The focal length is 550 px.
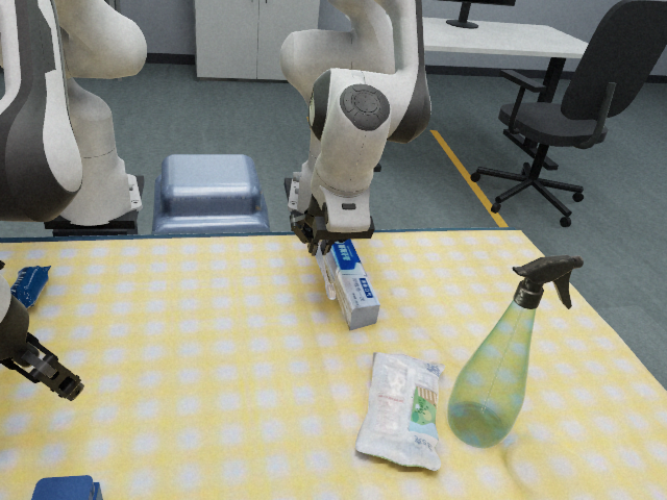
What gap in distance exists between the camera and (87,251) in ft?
3.438

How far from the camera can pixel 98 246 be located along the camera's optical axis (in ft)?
3.496

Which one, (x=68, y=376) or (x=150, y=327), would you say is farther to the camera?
(x=150, y=327)

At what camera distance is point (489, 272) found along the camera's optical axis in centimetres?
113.8

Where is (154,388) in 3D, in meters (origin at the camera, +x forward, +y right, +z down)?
(0.796, -0.259, 0.200)

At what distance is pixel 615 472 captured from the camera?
29.97 inches

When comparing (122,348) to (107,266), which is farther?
(107,266)

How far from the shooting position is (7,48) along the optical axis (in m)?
0.478

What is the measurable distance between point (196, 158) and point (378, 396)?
0.819 m

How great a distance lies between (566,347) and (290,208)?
62.9 centimetres

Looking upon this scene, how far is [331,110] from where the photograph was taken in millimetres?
735

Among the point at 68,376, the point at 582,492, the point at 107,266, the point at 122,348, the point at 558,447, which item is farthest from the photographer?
the point at 107,266

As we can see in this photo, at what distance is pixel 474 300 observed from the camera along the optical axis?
1053 mm

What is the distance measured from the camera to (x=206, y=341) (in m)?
0.885

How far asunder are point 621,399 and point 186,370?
27.03 inches

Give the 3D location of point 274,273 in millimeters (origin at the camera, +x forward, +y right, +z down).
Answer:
(1055, -113, 45)

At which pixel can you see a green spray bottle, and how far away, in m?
(498, 366), 0.701 m

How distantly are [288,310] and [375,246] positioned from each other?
29.0 centimetres
